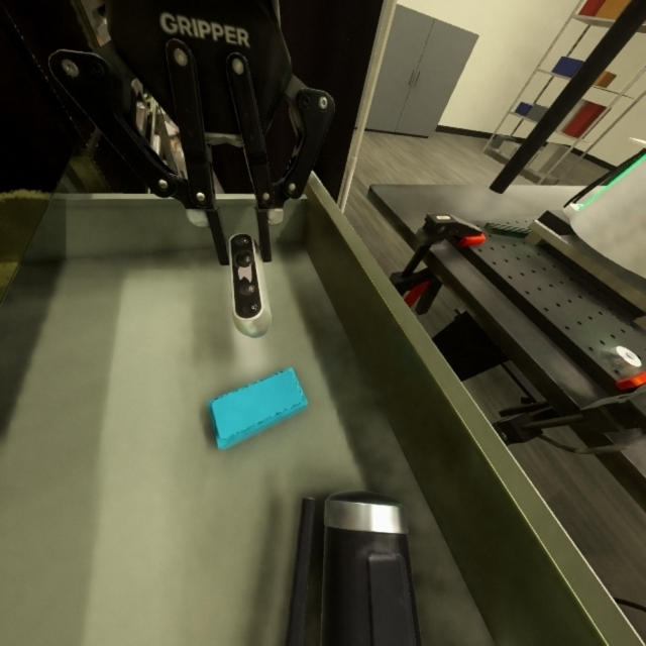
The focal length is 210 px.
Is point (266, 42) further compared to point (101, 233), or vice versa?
point (101, 233)

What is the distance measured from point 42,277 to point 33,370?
0.103m

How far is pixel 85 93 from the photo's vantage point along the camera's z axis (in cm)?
9.8

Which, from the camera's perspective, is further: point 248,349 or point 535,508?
point 248,349

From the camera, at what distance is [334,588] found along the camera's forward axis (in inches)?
3.93

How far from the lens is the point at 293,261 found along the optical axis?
27.2 centimetres

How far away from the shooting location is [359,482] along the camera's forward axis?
0.503 feet

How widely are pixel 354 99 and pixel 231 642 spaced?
1.356 metres

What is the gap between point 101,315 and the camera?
188 millimetres

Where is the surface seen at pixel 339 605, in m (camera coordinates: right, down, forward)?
(0.008, 0.128, 0.095)

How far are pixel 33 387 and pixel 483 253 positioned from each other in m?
0.459

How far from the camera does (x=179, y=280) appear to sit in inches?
8.83

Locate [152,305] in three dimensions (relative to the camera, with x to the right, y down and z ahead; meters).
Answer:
(-0.164, -0.017, 0.203)

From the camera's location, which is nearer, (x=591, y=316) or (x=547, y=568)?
(x=547, y=568)

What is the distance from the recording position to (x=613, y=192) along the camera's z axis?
0.808 ft

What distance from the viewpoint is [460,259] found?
0.284 meters

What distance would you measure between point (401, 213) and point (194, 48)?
294 millimetres

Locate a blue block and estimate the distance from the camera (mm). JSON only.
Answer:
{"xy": [281, 390], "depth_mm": 156}
